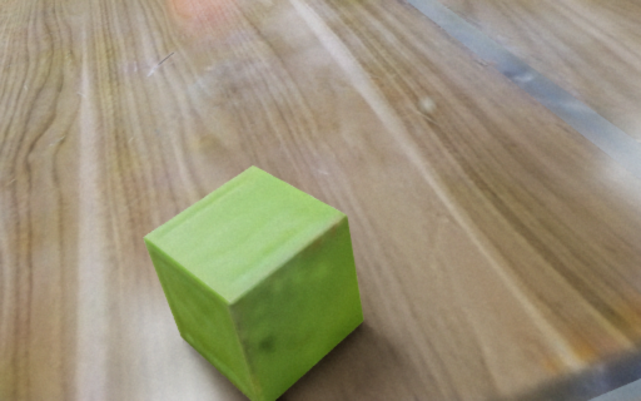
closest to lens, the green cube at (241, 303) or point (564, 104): the green cube at (241, 303)
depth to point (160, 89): 47.8 centimetres
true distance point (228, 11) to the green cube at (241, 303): 40.9 centimetres
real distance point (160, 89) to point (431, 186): 22.8 centimetres
